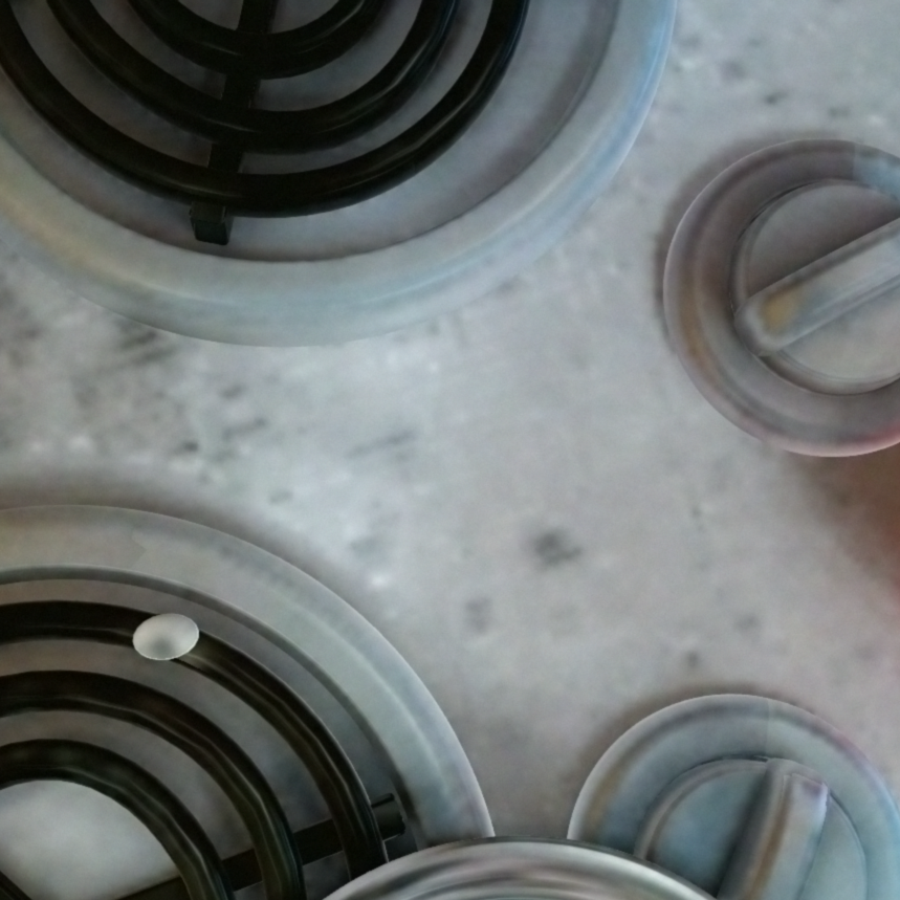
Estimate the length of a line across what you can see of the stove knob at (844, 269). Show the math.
Actual span: about 3.5 cm
Endpoints: (806, 387), (873, 185)
Span in the image = sqrt((873 - 806)^2 + (387 - 185)^2) = 213 px
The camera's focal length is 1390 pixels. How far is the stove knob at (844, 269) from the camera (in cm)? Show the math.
Depth = focal length * actual span / span in the image = 1390 * 3.5 / 213 = 22.8 cm
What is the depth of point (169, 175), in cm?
21.4
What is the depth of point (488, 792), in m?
0.220
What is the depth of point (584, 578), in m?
0.226
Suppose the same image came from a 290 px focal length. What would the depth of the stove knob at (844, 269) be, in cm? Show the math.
Depth = focal length * actual span / span in the image = 290 * 3.5 / 213 = 4.8 cm
